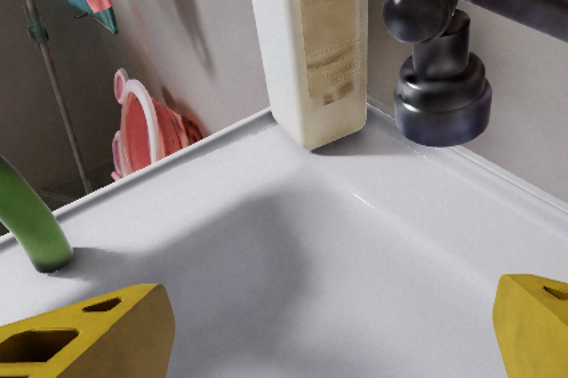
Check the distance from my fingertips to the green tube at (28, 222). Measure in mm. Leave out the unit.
329
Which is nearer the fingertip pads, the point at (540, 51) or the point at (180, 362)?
point at (540, 51)
